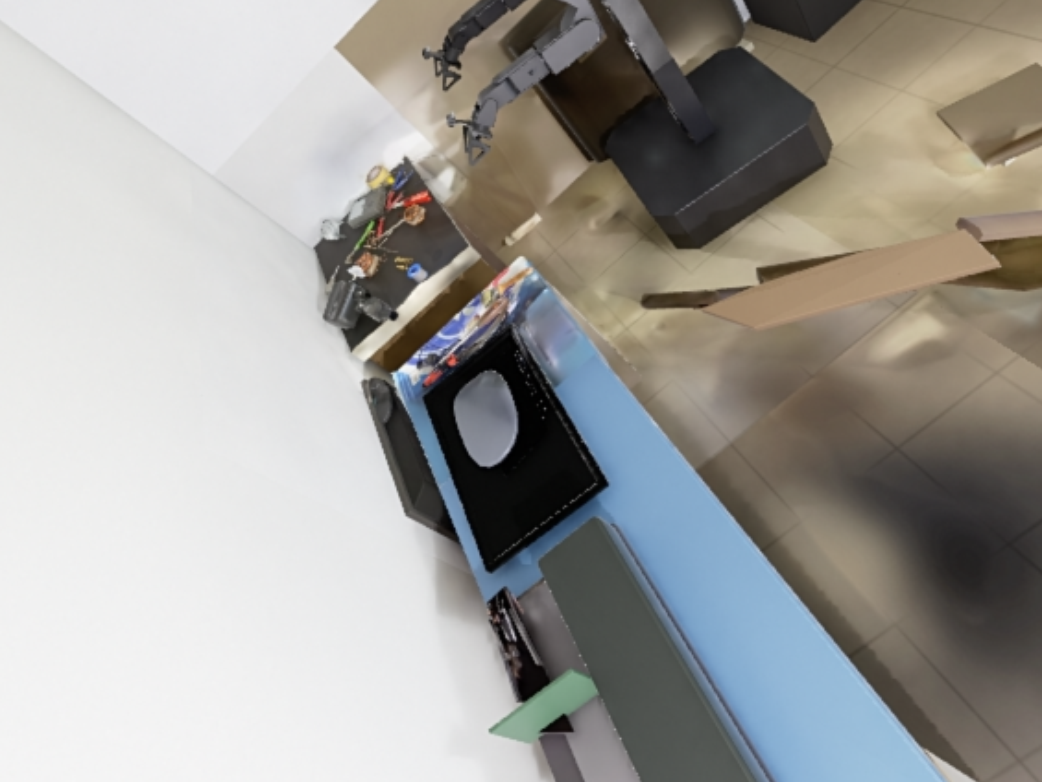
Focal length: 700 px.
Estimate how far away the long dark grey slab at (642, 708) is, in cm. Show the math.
Physical size ≈ 33.3 cm
Opposite edges: (549, 766), (707, 668)
Apparent size = √((707 − 549)² + (766 − 668)²) = 186 px
Depth = focal length × physical size / apparent size = 700 × 33.3 / 186 = 125.3 cm
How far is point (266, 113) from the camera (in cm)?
252.6
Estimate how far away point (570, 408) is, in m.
1.643
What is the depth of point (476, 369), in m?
1.878
